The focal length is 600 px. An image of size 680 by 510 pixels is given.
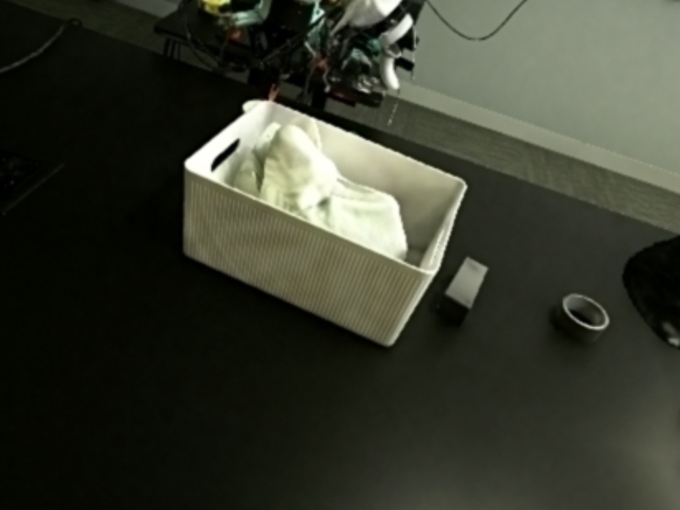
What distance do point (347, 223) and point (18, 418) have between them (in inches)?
21.26

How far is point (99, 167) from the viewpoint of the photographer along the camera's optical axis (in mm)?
1058

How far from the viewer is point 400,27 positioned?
1.382m

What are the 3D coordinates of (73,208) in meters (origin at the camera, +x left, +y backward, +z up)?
(0.428, -0.962, 0.075)

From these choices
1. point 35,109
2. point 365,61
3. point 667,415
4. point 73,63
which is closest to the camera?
point 667,415

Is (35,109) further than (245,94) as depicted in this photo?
No

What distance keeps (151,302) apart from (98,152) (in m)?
0.384

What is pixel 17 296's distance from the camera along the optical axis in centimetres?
80.7

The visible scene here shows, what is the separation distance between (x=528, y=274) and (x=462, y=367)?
316 millimetres

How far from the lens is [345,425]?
2.607 ft

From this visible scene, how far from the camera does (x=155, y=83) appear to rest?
4.382ft

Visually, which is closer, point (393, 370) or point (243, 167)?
point (393, 370)

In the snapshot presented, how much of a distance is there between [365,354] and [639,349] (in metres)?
0.521

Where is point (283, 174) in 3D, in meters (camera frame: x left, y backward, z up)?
(0.090, -0.944, 0.128)

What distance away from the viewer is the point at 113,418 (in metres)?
0.715

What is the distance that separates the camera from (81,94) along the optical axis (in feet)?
4.002

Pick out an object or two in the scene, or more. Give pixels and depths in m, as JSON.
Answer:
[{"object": "black jacket", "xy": [679, 312], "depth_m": 1.139}, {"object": "white storage box", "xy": [355, 284], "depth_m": 0.854}, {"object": "vr controller", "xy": [388, 55], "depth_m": 1.437}]

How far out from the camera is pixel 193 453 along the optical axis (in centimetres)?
71.0
